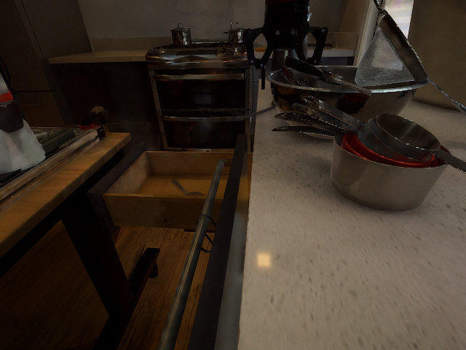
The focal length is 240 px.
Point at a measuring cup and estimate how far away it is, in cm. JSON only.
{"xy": [378, 148], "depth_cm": 19.4}
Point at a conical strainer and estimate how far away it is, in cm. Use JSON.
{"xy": [377, 64], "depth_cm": 27.7}
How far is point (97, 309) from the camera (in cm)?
107.6
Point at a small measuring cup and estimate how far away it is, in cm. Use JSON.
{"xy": [426, 144], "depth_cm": 20.8}
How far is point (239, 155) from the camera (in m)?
0.39
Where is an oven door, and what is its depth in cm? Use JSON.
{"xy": [238, 94], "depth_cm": 179.1}
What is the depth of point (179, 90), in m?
1.81
